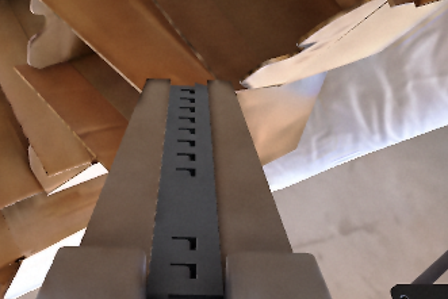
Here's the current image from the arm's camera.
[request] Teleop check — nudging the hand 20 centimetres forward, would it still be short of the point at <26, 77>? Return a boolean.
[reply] True
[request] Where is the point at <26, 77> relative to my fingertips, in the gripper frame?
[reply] Left: 12.7 centimetres, down: 10.0 centimetres and forward: 38.8 centimetres
